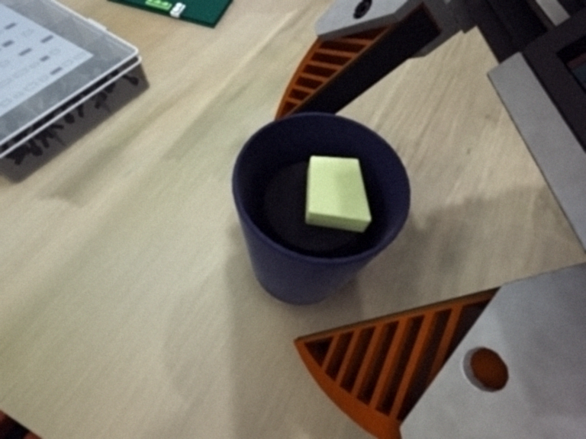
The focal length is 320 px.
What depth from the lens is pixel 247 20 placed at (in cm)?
32.3

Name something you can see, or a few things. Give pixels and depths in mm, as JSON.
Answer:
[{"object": "pale green block", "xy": [329, 179], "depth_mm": 140}]

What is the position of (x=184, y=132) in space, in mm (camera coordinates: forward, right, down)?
(251, -84, -67)

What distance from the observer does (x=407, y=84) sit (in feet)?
0.979

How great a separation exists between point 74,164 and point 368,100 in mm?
238

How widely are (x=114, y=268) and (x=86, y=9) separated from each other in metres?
0.271

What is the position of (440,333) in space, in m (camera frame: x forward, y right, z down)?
(0.096, 0.044, 0.034)

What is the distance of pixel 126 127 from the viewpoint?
0.817ft

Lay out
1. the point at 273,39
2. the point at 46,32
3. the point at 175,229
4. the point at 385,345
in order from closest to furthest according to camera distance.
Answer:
the point at 385,345
the point at 175,229
the point at 46,32
the point at 273,39

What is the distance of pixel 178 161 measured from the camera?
23.9cm

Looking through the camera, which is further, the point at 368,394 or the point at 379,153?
the point at 379,153

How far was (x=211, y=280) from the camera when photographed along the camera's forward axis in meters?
0.201

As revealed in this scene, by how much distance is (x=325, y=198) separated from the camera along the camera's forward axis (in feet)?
0.445

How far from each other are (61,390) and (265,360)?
0.106 meters

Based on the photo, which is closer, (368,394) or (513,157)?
(368,394)

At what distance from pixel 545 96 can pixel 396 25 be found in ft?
0.275

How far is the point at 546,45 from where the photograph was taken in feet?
0.227

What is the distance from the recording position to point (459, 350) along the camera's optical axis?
79mm
